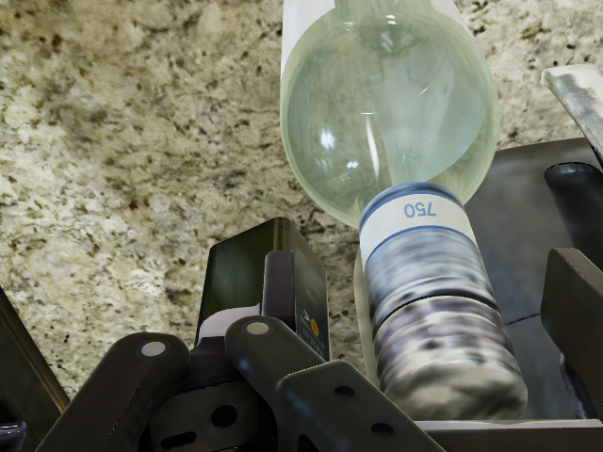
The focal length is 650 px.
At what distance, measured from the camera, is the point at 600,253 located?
342 millimetres

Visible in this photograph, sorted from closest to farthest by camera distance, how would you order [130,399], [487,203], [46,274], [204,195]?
1. [130,399]
2. [487,203]
3. [204,195]
4. [46,274]

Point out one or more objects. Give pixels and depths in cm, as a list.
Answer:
- clear bottle (356, 66): 19.1 cm

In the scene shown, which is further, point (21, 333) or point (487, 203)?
point (21, 333)

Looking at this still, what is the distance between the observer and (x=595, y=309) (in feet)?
0.449

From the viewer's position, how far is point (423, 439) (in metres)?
0.082

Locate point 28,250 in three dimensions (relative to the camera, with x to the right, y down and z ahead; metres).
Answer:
(-0.212, 0.019, 0.503)

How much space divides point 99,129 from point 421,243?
33.9 cm

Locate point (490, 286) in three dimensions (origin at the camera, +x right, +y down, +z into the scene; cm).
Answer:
(4.3, 1.4, 14.7)

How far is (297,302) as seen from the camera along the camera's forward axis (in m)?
0.424

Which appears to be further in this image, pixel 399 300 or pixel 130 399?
pixel 399 300

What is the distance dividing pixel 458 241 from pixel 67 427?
0.313 feet

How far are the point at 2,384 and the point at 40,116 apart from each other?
22.8cm

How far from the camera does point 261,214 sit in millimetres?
483

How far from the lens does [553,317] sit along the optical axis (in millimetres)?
160

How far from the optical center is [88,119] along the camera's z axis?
17.03 inches

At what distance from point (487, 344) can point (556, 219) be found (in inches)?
9.91

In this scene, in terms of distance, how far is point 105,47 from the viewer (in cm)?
40.2
